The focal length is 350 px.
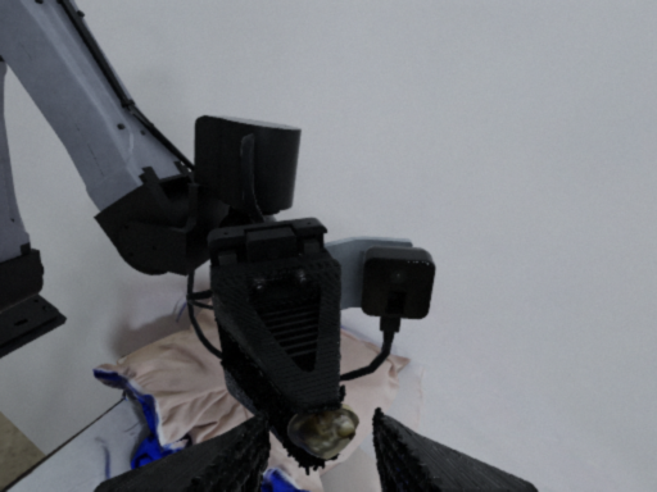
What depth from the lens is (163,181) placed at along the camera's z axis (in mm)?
270

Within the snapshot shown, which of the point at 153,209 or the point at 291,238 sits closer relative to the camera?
the point at 291,238

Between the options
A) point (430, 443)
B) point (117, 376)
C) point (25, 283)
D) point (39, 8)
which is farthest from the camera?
point (117, 376)

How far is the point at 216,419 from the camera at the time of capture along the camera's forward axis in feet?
1.287

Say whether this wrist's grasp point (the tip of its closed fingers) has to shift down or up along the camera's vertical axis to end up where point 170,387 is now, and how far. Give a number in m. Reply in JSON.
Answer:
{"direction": "down", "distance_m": 0.099}

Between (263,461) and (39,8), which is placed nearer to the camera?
(263,461)

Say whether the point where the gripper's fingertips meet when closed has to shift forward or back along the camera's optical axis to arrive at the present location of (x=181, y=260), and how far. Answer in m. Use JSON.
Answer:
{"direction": "forward", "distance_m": 0.119}

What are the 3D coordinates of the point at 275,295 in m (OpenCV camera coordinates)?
(-0.026, 0.024, 0.172)

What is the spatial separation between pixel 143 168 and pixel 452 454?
0.261 m

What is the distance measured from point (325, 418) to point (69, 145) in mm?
270

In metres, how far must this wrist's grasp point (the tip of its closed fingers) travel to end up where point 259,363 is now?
0.036

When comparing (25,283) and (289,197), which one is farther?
(25,283)

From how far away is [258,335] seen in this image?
0.487ft

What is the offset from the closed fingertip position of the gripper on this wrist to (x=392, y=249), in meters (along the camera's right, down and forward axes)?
(0.041, -0.071, 0.071)

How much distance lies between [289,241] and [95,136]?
0.179 meters

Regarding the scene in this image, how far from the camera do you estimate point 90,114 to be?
0.817ft

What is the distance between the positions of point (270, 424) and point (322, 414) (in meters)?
0.037

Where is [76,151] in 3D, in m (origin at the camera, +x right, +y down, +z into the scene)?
(-0.188, -0.070, 0.260)

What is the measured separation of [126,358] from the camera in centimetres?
51.9

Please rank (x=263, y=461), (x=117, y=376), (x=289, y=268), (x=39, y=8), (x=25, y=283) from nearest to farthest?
(x=263, y=461) → (x=289, y=268) → (x=39, y=8) → (x=25, y=283) → (x=117, y=376)

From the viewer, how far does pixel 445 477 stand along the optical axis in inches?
2.86

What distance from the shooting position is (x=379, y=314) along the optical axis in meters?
0.217

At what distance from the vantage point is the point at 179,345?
511mm

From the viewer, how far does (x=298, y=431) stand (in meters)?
0.130

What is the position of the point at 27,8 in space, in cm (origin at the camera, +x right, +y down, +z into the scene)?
(-20.0, -15.8, 23.1)

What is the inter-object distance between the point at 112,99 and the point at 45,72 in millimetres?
43

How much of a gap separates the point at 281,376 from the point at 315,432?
2.3 cm
